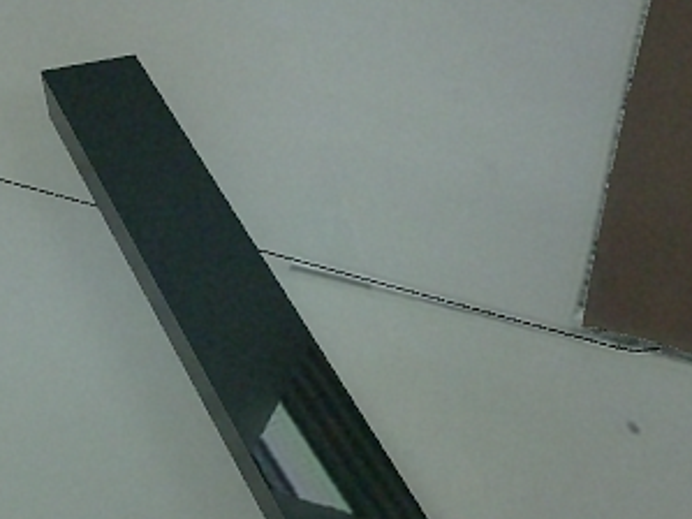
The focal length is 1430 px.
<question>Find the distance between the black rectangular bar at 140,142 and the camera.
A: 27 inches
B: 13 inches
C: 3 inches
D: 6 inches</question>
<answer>A</answer>
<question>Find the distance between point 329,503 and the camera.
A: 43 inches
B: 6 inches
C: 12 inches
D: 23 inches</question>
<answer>D</answer>
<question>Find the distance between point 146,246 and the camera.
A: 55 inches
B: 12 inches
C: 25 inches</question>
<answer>C</answer>
